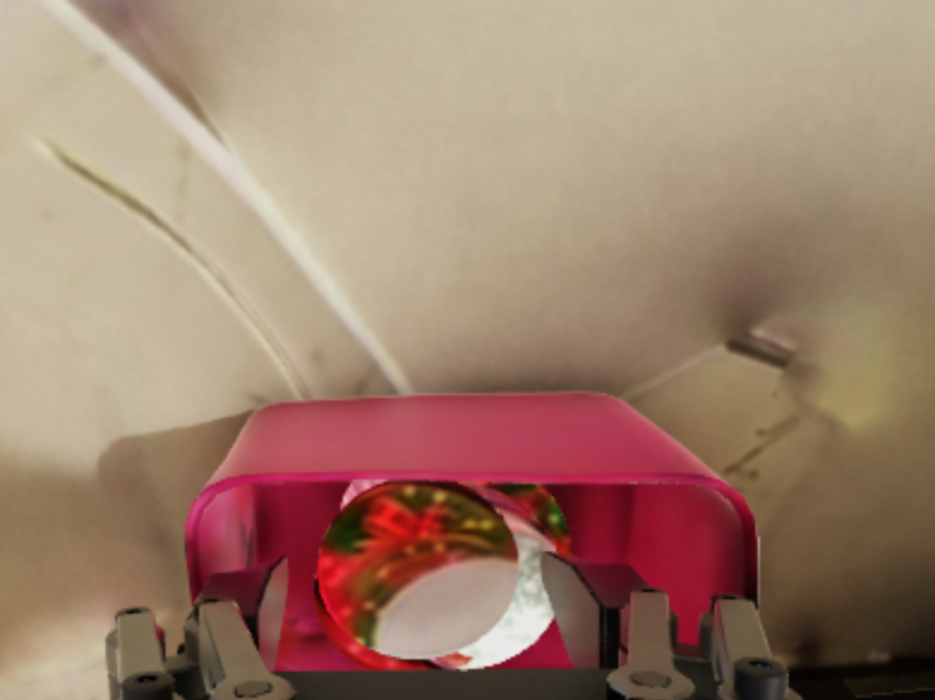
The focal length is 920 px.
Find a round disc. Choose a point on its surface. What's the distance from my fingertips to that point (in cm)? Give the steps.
Where the fingertips would meet: pixel (414, 564), depth ≈ 23.2 cm
Round disc: pixel (396, 581), depth ≈ 24.2 cm
Ahead = object depth − fingertip depth = 24.2 − 23.2 = 1.0 cm
Right of the fingertips ≈ -0.4 cm
Down from the fingertips ≈ 0.6 cm
Straight-line distance = √(ahead² + right² + down²) = √(1.0² + (-0.4)² + 0.6²) = 1.2 cm
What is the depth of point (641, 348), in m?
0.256
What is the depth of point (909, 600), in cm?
28.3
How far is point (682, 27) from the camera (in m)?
0.231
